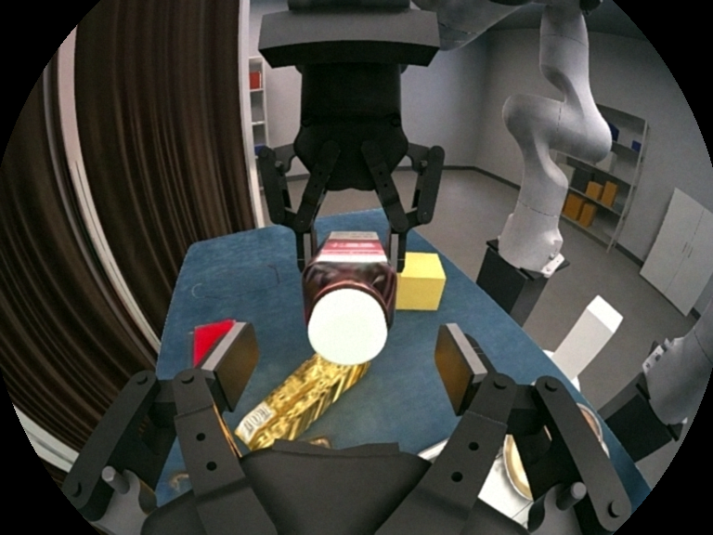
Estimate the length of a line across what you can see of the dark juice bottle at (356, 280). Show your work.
True size ~ 5.4 cm
Edges: (300, 278), (397, 283)
Size in pixels = sqrt((397 - 300)**2 + (283 - 278)**2) = 97 px
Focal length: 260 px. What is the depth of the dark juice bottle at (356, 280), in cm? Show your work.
Distance from the camera = focal length * true size / size in pixels = 260 * 5.4 / 97 = 14.5 cm
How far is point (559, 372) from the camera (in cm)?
28.6
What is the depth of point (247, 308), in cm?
40.5
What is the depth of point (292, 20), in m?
0.082
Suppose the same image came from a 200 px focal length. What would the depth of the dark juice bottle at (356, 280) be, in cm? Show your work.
Distance from the camera = focal length * true size / size in pixels = 200 * 5.4 / 97 = 11.1 cm
